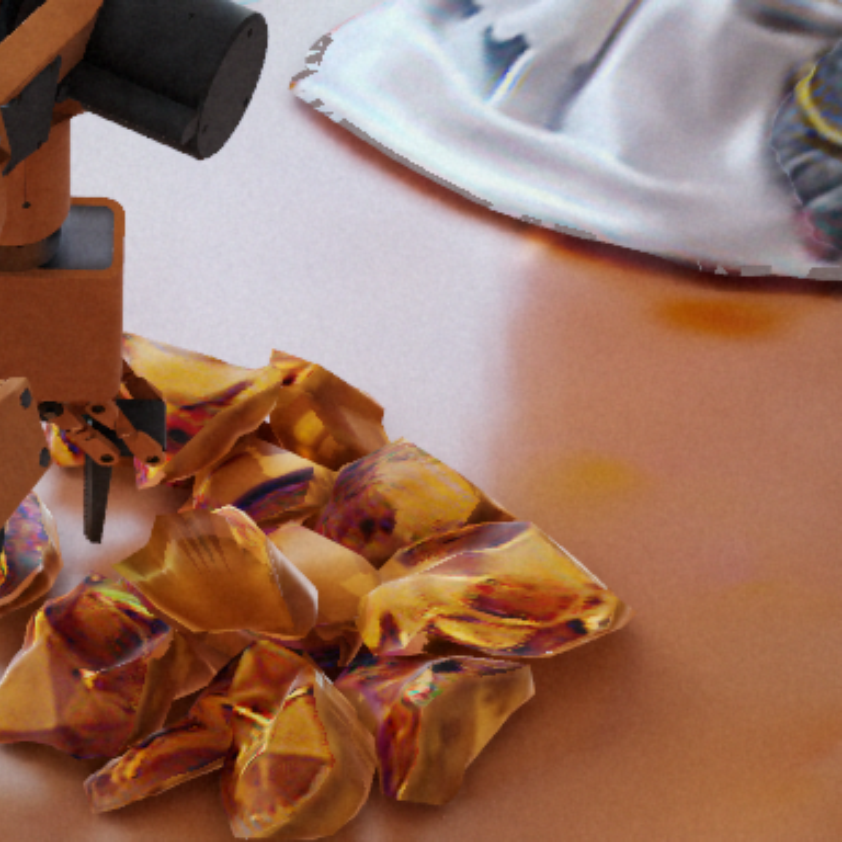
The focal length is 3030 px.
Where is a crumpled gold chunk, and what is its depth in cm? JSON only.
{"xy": [397, 707], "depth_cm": 122.1}
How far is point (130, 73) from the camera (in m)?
1.003
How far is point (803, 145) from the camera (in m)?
1.633
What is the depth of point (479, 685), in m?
1.238
